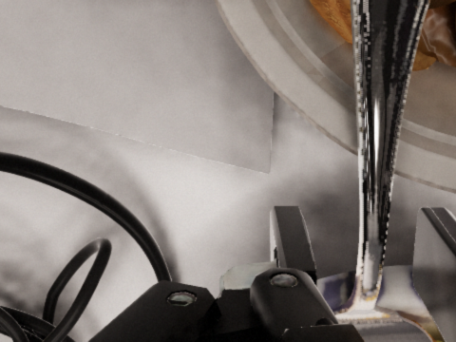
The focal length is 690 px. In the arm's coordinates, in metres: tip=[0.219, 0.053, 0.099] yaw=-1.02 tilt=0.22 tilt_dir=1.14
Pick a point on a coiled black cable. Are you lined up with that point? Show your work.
Coiled black cable: pixel (0, 318)
Spot straight below the gripper: (346, 205)
Error right in the picture ≈ -0.100 m
Error up in the picture ≈ -0.027 m
Picture right, in the arm's axes = (cos(yaw), sin(yaw)) = (cos(-1.02), sin(-1.02)) = (0.523, -0.852)
Picture up, in the arm's axes = (-sin(yaw), cos(yaw)) = (0.852, 0.523)
Move = error right * picture right + error up * picture up = -0.100 * (0.523, -0.852) + (-0.027) * (0.852, 0.523) = (-0.075, 0.071) m
New position = tip + move = (0.219, 0.053) + (-0.075, 0.071) = (0.144, 0.124) m
Distance to move = sqrt((-0.075)^2 + 0.071^2) = 0.103 m
Lined up (within 0.02 m)? 0.103 >= 0.02, so no
